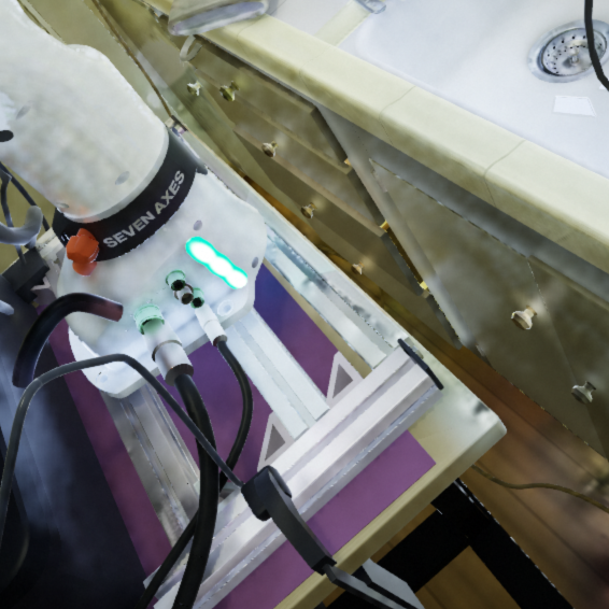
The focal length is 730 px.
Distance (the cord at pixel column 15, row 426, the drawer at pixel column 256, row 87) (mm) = 846
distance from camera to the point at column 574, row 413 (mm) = 1219
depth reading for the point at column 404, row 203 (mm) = 1020
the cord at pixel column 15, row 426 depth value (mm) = 371
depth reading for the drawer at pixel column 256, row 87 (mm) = 1115
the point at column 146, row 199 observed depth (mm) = 564
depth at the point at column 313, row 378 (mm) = 640
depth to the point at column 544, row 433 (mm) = 1468
